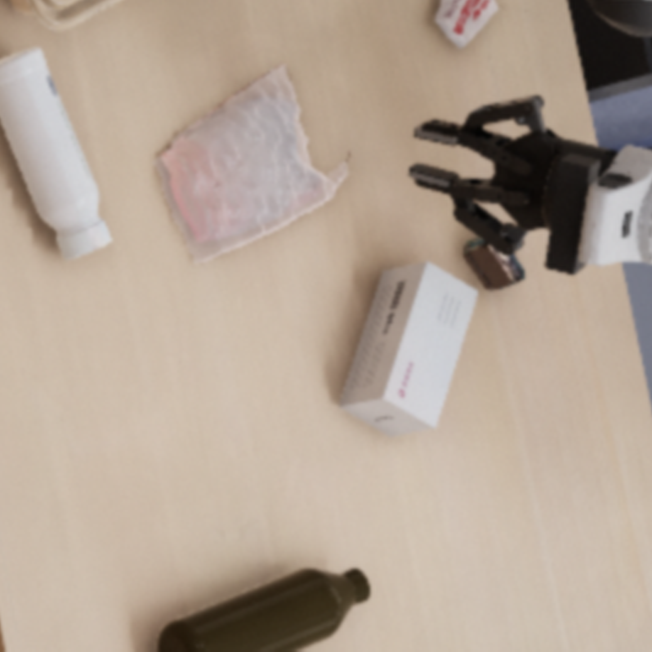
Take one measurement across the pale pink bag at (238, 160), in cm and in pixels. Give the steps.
Physical span ≈ 11.4 cm
Edges: (207, 112), (280, 227)
Apparent span = √((280 - 207)² + (227 - 112)²) = 136 px
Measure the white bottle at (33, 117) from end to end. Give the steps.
Physical span ≈ 15.1 cm
Edges: (8, 56), (81, 230)
Apparent span = √((81 - 8)² + (230 - 56)²) = 189 px
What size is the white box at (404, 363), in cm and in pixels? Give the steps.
Physical span ≈ 14.5 cm
Edges: (382, 431), (436, 267)
Apparent span = √((436 - 382)² + (431 - 267)²) = 173 px
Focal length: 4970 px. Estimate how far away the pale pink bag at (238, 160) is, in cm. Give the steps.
Distance from the camera = focal length × physical span / apparent span = 4970 × 11.4 / 136 = 416.6 cm
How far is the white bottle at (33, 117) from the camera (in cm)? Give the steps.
Distance from the camera = focal length × physical span / apparent span = 4970 × 15.1 / 189 = 397.1 cm
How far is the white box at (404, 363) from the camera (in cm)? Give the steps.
Distance from the camera = focal length × physical span / apparent span = 4970 × 14.5 / 173 = 416.6 cm
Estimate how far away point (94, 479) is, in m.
4.009
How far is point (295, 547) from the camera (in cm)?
411.9
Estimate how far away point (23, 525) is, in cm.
396.1
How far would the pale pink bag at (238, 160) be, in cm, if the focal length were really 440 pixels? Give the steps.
Distance from the camera = focal length × physical span / apparent span = 440 × 11.4 / 136 = 36.9 cm
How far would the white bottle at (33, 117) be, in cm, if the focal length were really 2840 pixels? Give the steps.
Distance from the camera = focal length × physical span / apparent span = 2840 × 15.1 / 189 = 226.9 cm
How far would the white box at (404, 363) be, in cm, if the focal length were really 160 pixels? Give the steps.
Distance from the camera = focal length × physical span / apparent span = 160 × 14.5 / 173 = 13.4 cm
